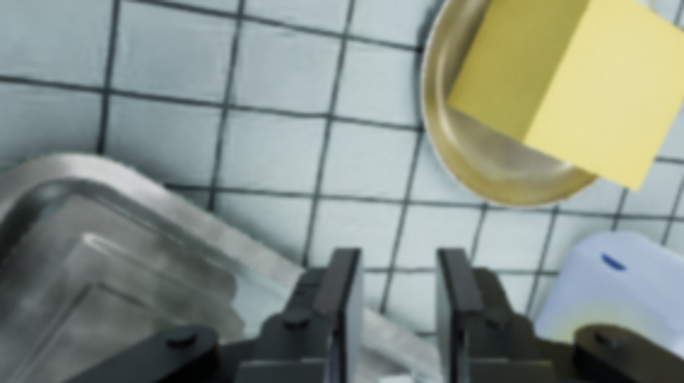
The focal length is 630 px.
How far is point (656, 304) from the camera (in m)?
0.304
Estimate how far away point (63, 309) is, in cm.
26.7
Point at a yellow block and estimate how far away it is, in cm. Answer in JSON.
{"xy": [576, 61], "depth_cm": 24.6}
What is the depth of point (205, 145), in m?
0.270
